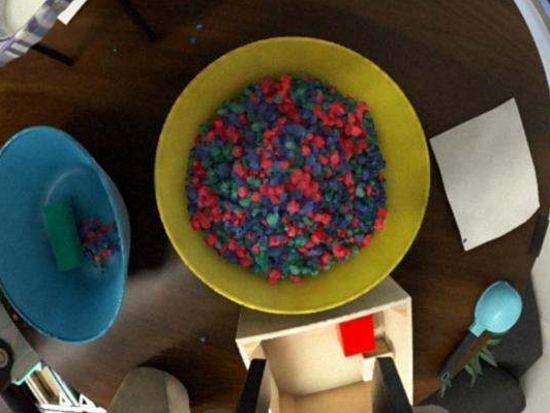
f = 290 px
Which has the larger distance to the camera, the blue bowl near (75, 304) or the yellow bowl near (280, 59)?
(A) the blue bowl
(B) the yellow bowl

(A) the blue bowl

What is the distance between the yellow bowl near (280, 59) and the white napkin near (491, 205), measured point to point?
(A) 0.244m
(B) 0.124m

(A) 0.244m

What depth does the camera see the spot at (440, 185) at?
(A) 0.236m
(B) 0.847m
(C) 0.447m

(A) 0.236m

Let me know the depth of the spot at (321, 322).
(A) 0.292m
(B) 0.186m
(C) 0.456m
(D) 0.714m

(B) 0.186m

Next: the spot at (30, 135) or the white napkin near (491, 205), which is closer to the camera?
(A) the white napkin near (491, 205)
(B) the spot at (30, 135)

(B) the spot at (30, 135)

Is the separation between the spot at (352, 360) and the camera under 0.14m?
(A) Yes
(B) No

(B) No

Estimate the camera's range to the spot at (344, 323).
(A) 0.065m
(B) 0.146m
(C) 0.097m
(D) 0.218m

(D) 0.218m

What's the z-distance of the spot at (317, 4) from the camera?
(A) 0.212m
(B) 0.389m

(A) 0.212m

